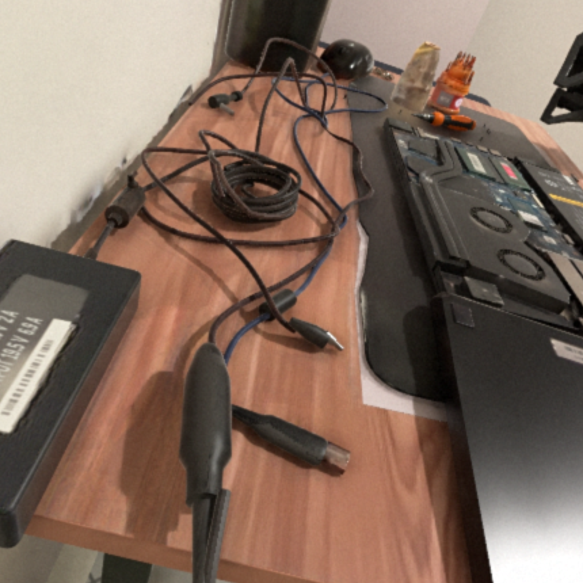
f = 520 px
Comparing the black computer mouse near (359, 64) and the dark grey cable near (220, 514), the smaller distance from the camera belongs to the dark grey cable.
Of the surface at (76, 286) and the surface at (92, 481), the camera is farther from the surface at (76, 286).
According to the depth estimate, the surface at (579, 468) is eleven inches from the camera.
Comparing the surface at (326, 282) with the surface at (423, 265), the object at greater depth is the surface at (423, 265).
